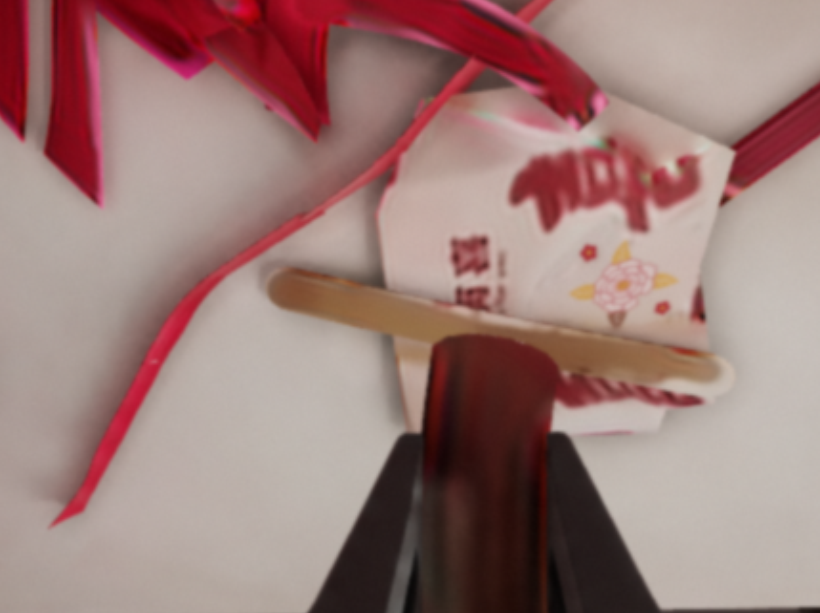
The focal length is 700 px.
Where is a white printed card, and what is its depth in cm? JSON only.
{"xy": [492, 195], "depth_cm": 21.0}
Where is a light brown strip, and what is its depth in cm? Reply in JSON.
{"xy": [671, 375], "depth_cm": 21.6}
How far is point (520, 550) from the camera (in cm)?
10.0
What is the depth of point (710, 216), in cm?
20.2
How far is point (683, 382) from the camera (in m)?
0.217
